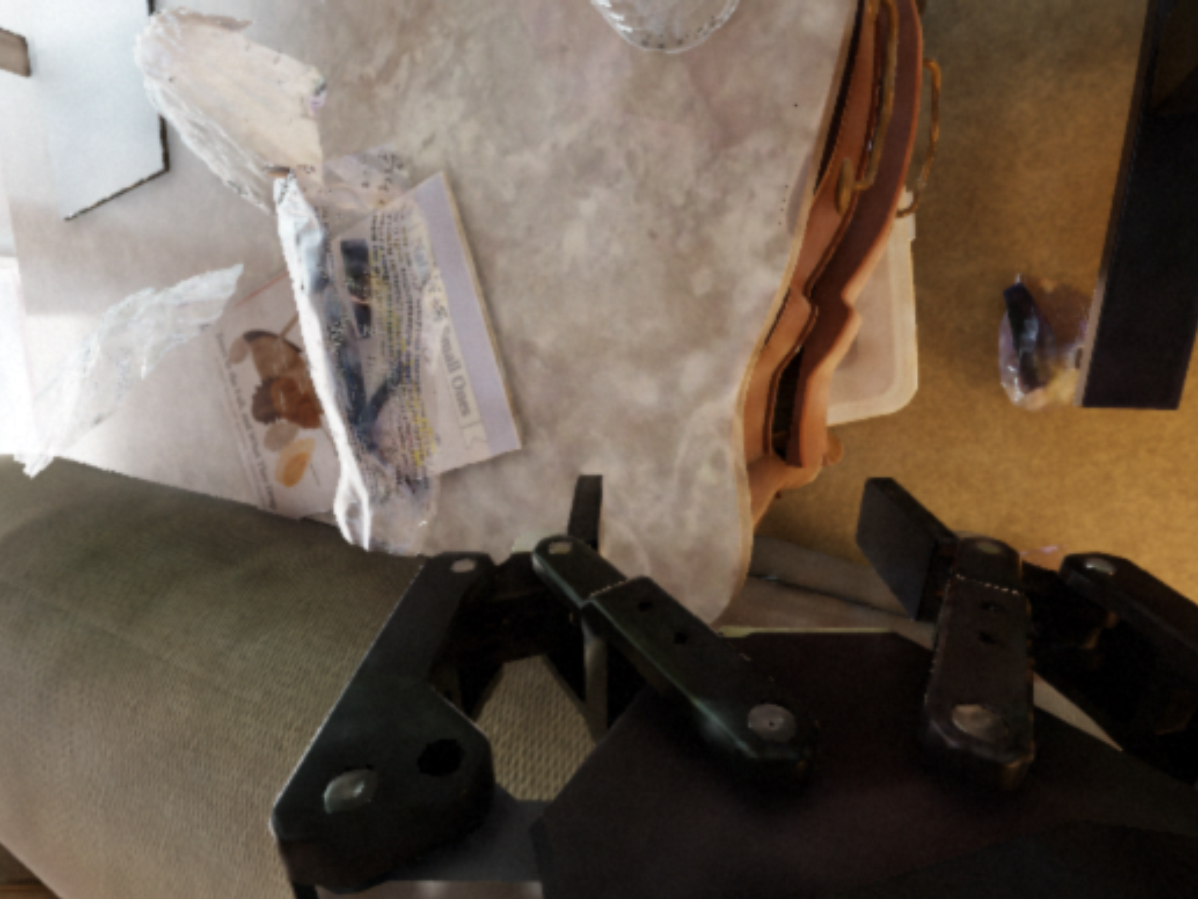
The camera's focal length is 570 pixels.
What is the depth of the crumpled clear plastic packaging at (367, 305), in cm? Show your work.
Physical span ~ 21.5 cm
Endpoints: (337, 155), (418, 553)
Span in the image = sqrt((418 - 337)**2 + (553 - 155)**2) = 406 px
Depth = focal length * physical span / span in the image = 570 * 21.5 / 406 = 30.2 cm
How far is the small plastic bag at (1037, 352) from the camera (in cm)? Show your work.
Physical span ~ 14.1 cm
Endpoints: (1028, 409), (1051, 280)
Span in the image = sqrt((1051 - 1028)**2 + (409 - 280)**2) = 131 px
Depth = focal length * physical span / span in the image = 570 * 14.1 / 131 = 61.4 cm
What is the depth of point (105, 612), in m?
0.301
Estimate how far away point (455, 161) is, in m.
0.295
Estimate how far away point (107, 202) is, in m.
0.421
